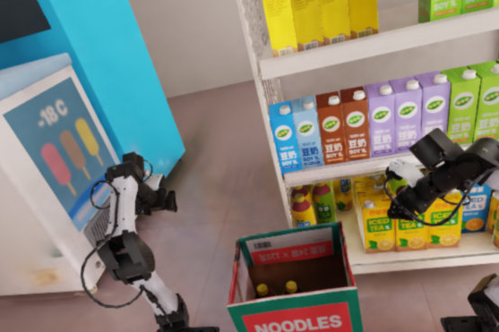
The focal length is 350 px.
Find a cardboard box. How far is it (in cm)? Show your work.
Pixel: (306, 325)
Edge pixels: (233, 323), (359, 304)
Size in pixels = sqrt((359 - 233)^2 + (323 - 304)^2) = 127 px
Actual size ≈ 29.0 cm
Depth = focal length * actual size / size in pixels = 350 * 29.0 / 127 = 79.9 cm
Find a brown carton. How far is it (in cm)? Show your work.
Pixel: (359, 129)
Edge pixels: (352, 87), (359, 159)
Size in pixels = sqrt((359 - 352)^2 + (159 - 87)^2) = 72 px
Actual size ≈ 20.0 cm
Depth = focal length * actual size / size in pixels = 350 * 20.0 / 72 = 97.2 cm
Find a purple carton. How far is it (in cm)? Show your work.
Pixel: (404, 119)
Edge pixels: (394, 115), (420, 113)
Size in pixels = sqrt((420 - 394)^2 + (115 - 113)^2) = 26 px
Actual size ≈ 6.5 cm
Depth = focal length * actual size / size in pixels = 350 * 6.5 / 26 = 87.5 cm
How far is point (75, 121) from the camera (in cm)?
150.4
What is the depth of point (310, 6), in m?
0.80
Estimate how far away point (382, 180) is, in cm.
118.3
